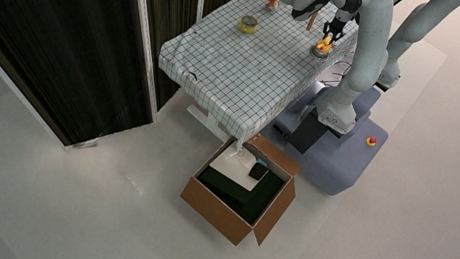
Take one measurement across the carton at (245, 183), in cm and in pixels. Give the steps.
True size ≈ 62.2 cm
Edge pixels: (213, 226), (275, 146)
Apparent size = √((275 - 213)² + (226 - 146)²) = 101 px
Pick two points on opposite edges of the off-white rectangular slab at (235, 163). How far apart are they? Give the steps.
True size ≈ 26.6 cm
Edge pixels: (222, 152), (257, 183)
Apparent size = √((257 - 222)² + (183 - 152)²) = 47 px
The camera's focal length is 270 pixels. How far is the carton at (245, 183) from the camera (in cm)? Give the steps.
Distance from the camera = focal length · true size / apparent size = 270 · 62.2 / 101 = 166.3 cm
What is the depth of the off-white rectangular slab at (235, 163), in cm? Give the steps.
Distance from the camera = focal length · true size / apparent size = 270 · 26.6 / 47 = 152.8 cm
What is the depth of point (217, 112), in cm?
149.0
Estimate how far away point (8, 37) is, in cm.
108.4
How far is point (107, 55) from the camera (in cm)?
133.8
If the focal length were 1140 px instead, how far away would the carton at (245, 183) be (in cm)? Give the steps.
Distance from the camera = focal length · true size / apparent size = 1140 · 62.2 / 101 = 702.1 cm
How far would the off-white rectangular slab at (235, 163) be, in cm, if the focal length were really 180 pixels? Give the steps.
Distance from the camera = focal length · true size / apparent size = 180 · 26.6 / 47 = 101.9 cm
